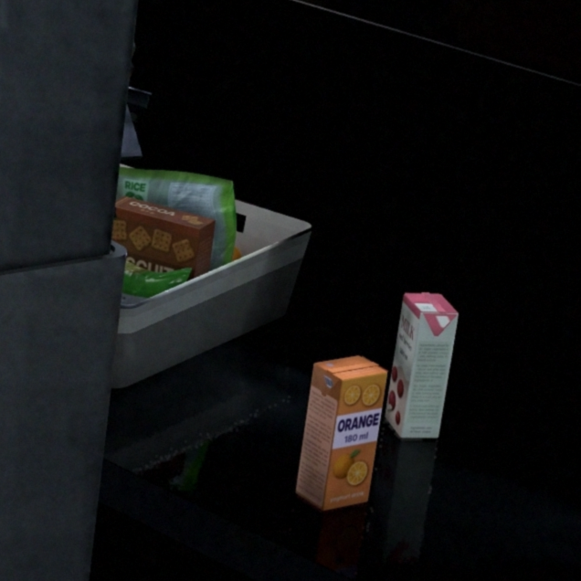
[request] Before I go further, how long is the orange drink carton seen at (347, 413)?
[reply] ~0.13 m
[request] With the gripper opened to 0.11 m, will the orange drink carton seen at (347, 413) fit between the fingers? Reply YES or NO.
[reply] YES
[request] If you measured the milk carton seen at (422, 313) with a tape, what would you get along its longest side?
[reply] ~0.13 m
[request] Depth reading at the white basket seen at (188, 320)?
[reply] ~2.32 m
